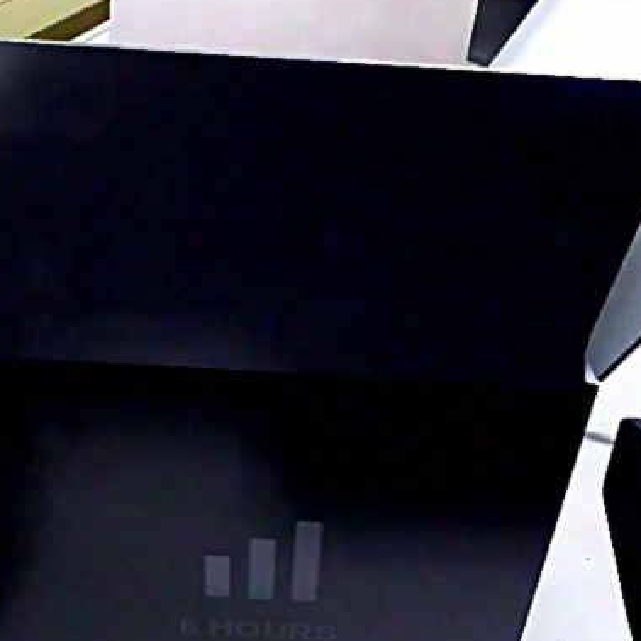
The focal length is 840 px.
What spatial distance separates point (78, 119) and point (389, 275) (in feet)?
0.082

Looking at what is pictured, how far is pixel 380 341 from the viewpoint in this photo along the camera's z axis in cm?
6.7

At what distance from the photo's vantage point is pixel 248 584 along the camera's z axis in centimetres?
8.5

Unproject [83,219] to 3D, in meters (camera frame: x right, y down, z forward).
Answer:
(-0.017, -0.007, 0.060)

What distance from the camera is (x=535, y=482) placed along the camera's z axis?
0.076 metres

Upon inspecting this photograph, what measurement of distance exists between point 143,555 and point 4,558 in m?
0.014

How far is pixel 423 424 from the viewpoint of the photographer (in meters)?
0.073

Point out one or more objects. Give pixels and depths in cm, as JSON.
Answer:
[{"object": "open black box", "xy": [299, 521], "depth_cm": 8.0}]

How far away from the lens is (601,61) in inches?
3.60

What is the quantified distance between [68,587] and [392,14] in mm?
86

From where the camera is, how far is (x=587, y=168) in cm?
5.7

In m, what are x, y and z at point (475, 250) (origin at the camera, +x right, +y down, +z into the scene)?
(0.011, -0.005, 0.061)

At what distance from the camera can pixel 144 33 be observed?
0.119m

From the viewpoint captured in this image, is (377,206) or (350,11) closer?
(377,206)

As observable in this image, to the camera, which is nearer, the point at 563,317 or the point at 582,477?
the point at 563,317

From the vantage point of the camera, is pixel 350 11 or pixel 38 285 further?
pixel 350 11

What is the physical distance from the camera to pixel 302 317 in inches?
2.58
